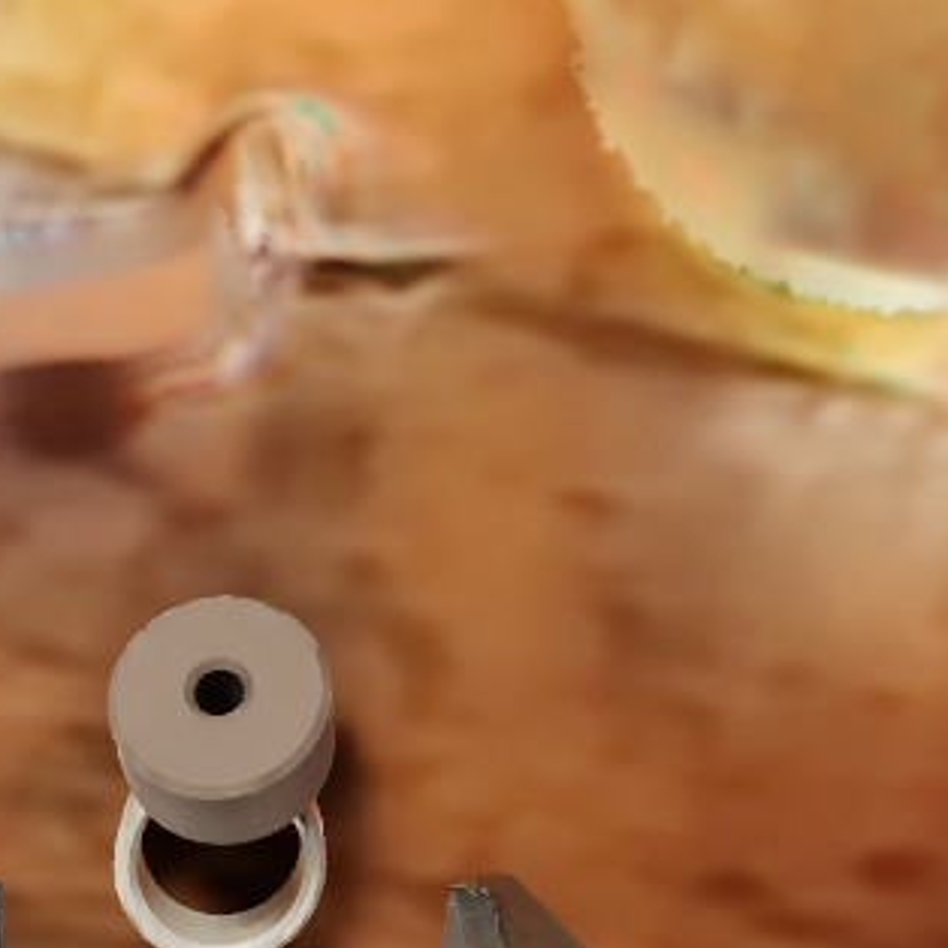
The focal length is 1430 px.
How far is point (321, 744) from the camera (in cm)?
11.0
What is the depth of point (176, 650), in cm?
11.4
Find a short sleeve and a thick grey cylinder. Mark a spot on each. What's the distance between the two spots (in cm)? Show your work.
Short sleeve: at (264, 934), depth ≈ 11.9 cm
Thick grey cylinder: at (197, 683), depth ≈ 11.3 cm
Offset across the image ≈ 2.3 cm
Depth offset = 11.9 - 11.3 = 0.6 cm
Distance = √(offset across the image² + depth offset²) = √(2.3² + 0.6²) = 2.4 cm
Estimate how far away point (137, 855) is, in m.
0.120
